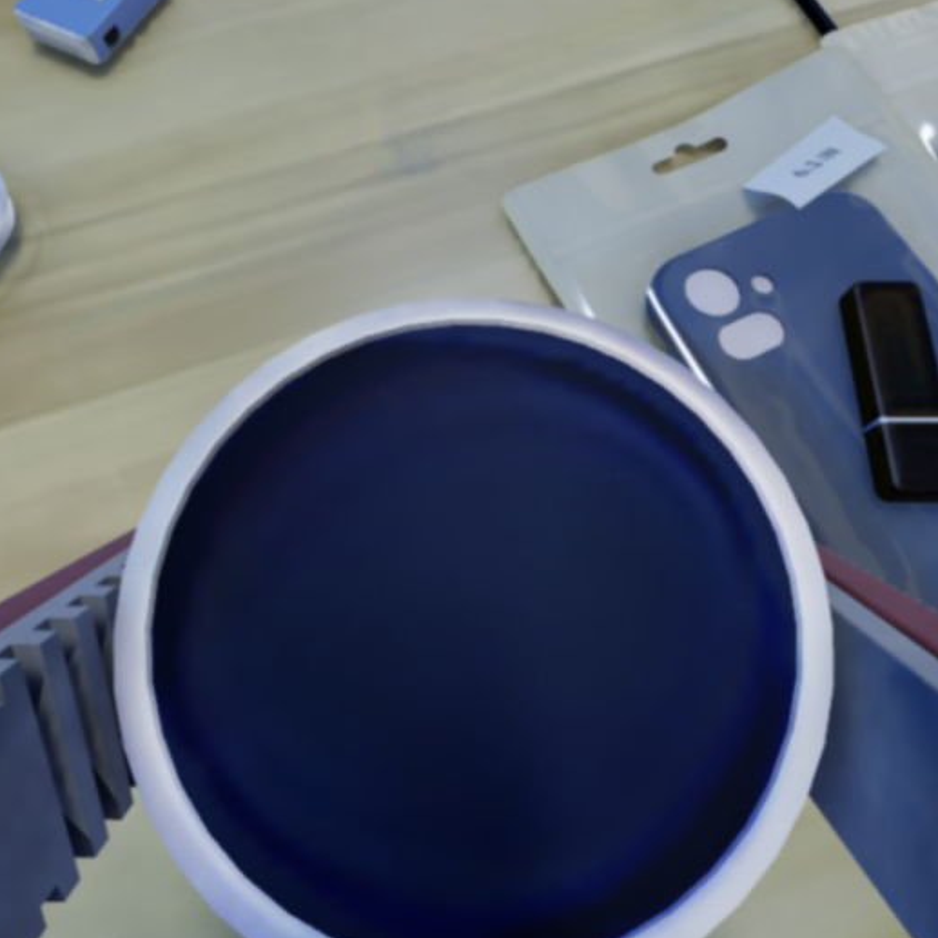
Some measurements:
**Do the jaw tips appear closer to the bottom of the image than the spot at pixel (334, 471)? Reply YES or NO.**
YES.

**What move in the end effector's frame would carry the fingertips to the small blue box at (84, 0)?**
It's 11.9 cm to the left, 12.6 cm up and 16.4 cm forward in the gripper's frame.

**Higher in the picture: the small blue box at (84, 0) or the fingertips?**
The small blue box at (84, 0) is higher in the picture.

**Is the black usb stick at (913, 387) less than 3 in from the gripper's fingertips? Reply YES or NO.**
NO

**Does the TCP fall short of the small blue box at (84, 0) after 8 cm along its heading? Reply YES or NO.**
YES

